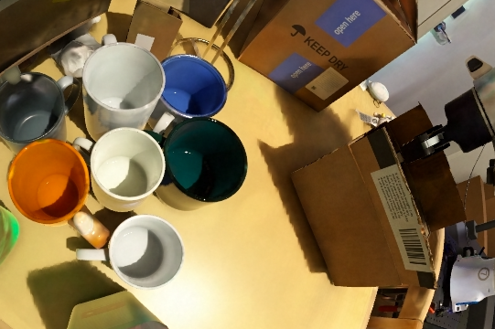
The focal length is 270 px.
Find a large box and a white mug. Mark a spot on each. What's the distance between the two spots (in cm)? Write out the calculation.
Large box: pixel (303, 40), depth ≈ 43.1 cm
White mug: pixel (122, 152), depth ≈ 34.0 cm
Gap in the image plane ≈ 32.9 cm
Depth gap = 43.1 − 34.0 = 9.1 cm
Straight-line distance = √(gap in the image plane² + depth gap²) = √(32.9² + 9.1²) = 34.1 cm
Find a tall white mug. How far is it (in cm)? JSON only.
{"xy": [122, 74], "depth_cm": 33.5}
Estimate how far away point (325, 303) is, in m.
0.394
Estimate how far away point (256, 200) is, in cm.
42.1
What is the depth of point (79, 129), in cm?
35.3
